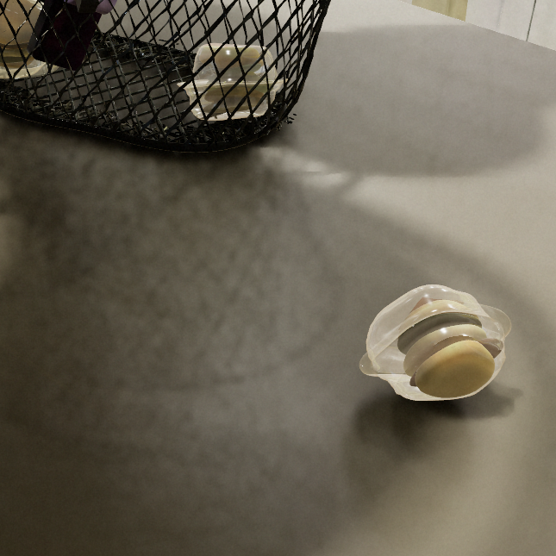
- Would a ruler show the wrapped sweet at (429, 364) as wider than 0.1 metres? Return a boolean.
- False
